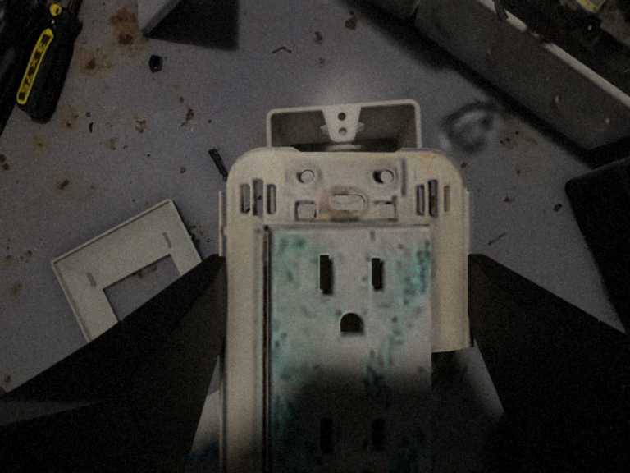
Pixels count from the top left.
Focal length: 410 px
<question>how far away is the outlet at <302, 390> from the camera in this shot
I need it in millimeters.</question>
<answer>99</answer>
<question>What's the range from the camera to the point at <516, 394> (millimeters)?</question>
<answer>85</answer>
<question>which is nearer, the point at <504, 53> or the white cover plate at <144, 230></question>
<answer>point at <504, 53></answer>
